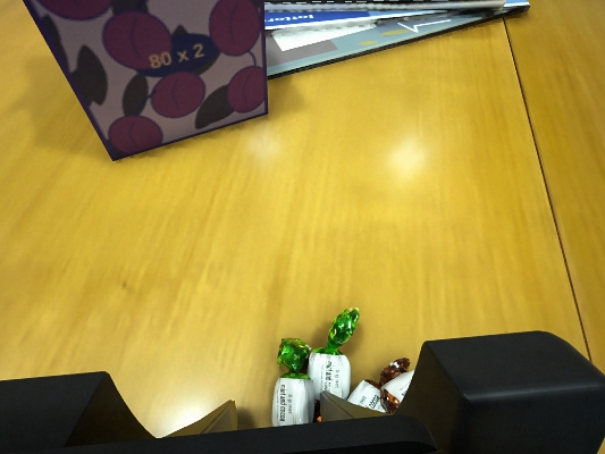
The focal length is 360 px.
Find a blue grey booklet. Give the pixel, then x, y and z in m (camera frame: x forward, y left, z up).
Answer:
(295, 20), at (0.314, 0.006, 0.179)

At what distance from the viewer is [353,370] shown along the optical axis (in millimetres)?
169

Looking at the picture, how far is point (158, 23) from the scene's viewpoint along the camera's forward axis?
0.594 ft

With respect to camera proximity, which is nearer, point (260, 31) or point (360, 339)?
point (360, 339)

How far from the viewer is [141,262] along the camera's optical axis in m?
0.19

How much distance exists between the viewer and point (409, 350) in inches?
6.92

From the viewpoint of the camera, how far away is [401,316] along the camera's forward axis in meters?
0.18

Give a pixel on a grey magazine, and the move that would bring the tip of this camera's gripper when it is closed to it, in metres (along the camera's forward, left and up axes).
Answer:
(278,49), offset (0.151, 0.010, 0.223)

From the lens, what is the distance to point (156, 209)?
0.21m

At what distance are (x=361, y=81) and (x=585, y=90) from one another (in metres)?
0.17

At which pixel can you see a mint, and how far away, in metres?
[301, 408], 0.145 metres

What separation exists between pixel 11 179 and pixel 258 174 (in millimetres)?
158

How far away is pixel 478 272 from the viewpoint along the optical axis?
20.1cm

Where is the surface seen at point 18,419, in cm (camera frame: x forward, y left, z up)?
(4.0, 3.3, -2.3)

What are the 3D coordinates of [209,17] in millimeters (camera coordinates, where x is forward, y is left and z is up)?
(191, 50, 112)

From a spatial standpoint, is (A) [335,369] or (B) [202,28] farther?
(B) [202,28]

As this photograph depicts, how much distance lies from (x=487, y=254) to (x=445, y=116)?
115 millimetres

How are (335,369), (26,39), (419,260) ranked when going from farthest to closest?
1. (26,39)
2. (419,260)
3. (335,369)

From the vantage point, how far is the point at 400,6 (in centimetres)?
32.3

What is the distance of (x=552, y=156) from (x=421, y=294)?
0.15 metres
